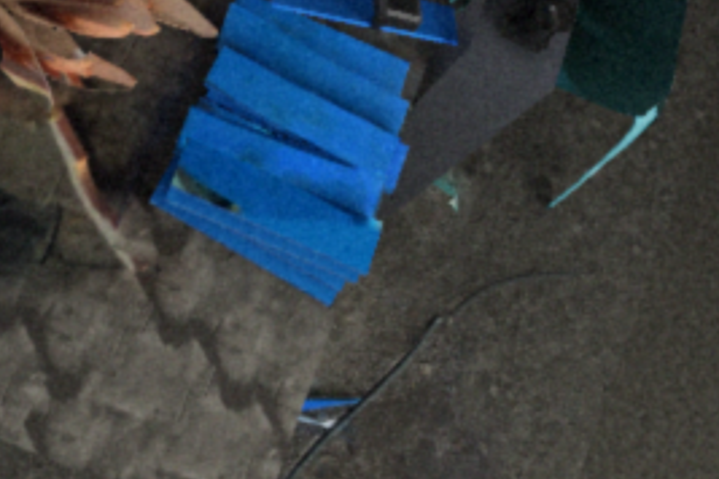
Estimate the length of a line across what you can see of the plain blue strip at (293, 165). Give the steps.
Physical size ≈ 29.1 cm
Endpoints: (183, 128), (382, 195)
Size in pixels = √((382 - 183)² + (195 - 128)²) = 210 px
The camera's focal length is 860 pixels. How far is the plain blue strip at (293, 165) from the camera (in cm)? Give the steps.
Distance from the camera = focal length · physical size / size in pixels = 860 · 29.1 / 210 = 119.2 cm
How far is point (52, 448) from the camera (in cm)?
104.4
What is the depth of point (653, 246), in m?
2.126
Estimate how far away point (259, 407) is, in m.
1.123
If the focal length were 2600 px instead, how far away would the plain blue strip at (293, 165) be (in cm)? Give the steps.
Distance from the camera = focal length · physical size / size in pixels = 2600 · 29.1 / 210 = 360.3 cm
